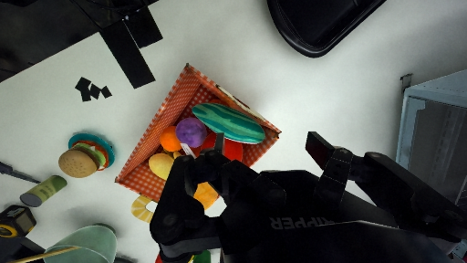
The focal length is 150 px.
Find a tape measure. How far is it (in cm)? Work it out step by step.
Location: (12, 220)
Edges: (18, 205), (18, 238)
Span in pixels = 238 − 205 = 33 px
True span ≈ 9.0 cm
Distance from the camera = focal length × true span ÷ span in pixels = 150 × 9.0 ÷ 33 = 40.9 cm
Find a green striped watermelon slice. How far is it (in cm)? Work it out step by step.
Location: (233, 119)
Edges: (195, 106), (263, 140)
Span in pixels = √((263 − 195)² + (140 − 106)²) = 76 px
True span ≈ 12.8 cm
Distance from the camera = focal length × true span ÷ span in pixels = 150 × 12.8 ÷ 76 = 25.3 cm
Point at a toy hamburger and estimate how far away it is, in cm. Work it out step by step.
Location: (69, 161)
Edges: (77, 150), (77, 178)
Span in pixels = 178 − 150 = 28 px
True span ≈ 5.8 cm
Distance from the camera = focal length × true span ÷ span in pixels = 150 × 5.8 ÷ 28 = 31.1 cm
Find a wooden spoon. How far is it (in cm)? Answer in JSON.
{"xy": [74, 247], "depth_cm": 42.2}
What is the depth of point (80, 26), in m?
0.900
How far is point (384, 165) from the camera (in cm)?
9.8
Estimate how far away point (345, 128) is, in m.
0.366
